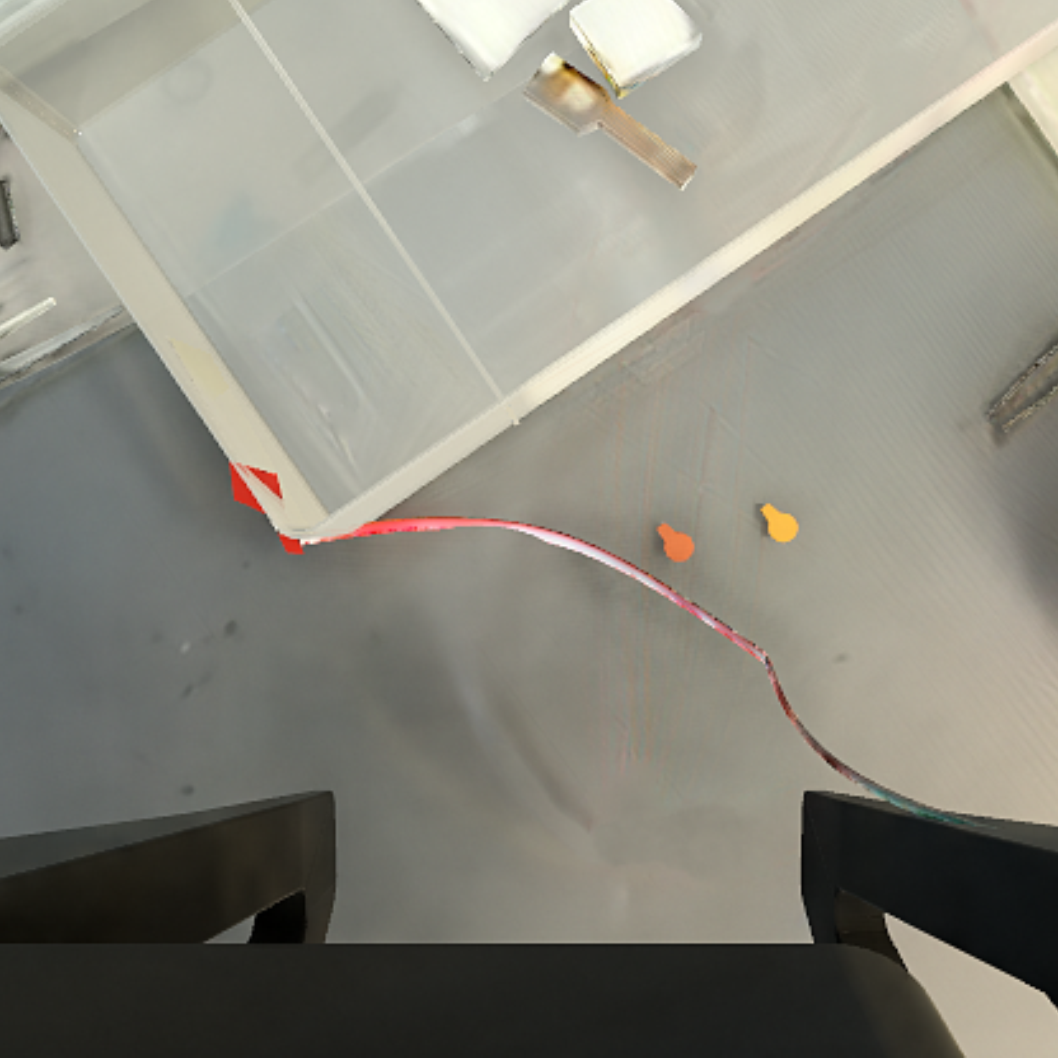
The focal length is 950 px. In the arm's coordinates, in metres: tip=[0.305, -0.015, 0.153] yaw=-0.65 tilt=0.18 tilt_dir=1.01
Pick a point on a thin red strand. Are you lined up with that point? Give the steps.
Thin red strand: pixel (657, 586)
Going straight down, the gripper lands at: (570, 736)
Gap right in the image ≈ 0.015 m
Gap up in the image ≈ 0.029 m
Image right, in the arm's axes = (cos(yaw), sin(yaw)) = (cos(-0.65), sin(-0.65)) = (0.796, -0.605)
Image up, in the arm's axes = (-sin(yaw), cos(yaw)) = (0.605, 0.796)
Move = gap right × image right + gap up × image up = 0.015 × (0.796, -0.605) + 0.029 × (0.605, 0.796) = (0.029, 0.014) m
New position = tip + move = (0.305, -0.015) + (0.029, 0.014) = (0.334, -0.001) m
Length of the move = √(0.029² + 0.014²) = 0.032 m
Lined up (within 0.02 m)? 0.032 ≥ 0.02, so no
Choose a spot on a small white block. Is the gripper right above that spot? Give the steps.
Small white block: pixel (637, 39)
Going straight down, the gripper lands at: (570, 736)
Gap right in the image ≈ 0.014 m
Gap up in the image ≈ 0.136 m
Image right, in the arm's axes = (cos(yaw), sin(yaw)) = (cos(-0.65), sin(-0.65)) = (0.796, -0.605)
Image up, in the arm's axes = (-sin(yaw), cos(yaw)) = (0.605, 0.796)
Move = gap right × image right + gap up × image up = 0.014 × (0.796, -0.605) + 0.136 × (0.605, 0.796) = (0.093, 0.100) m
New position = tip + move = (0.305, -0.015) + (0.093, 0.100) = (0.398, 0.085) m
Length of the move = √(0.093² + 0.100²) = 0.137 m
Lined up (within 0.02 m)? 0.137 ≥ 0.02, so no
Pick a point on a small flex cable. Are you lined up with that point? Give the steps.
Small flex cable: pixel (558, 87)
Going straight down, the gripper lands at: (570, 736)
Gap right in the image ≈ -0.003 m
Gap up in the image ≈ 0.127 m
Image right, in the arm's axes = (cos(yaw), sin(yaw)) = (cos(-0.65), sin(-0.65)) = (0.796, -0.605)
Image up, in the arm's axes = (-sin(yaw), cos(yaw)) = (0.605, 0.796)
Move = gap right × image right + gap up × image up = -0.003 × (0.796, -0.605) + 0.127 × (0.605, 0.796) = (0.074, 0.103) m
New position = tip + move = (0.305, -0.015) + (0.074, 0.103) = (0.379, 0.088) m
Length of the move = √(0.074² + 0.103²) = 0.127 m
Lined up (within 0.02 m)? 0.127 ≥ 0.02, so no
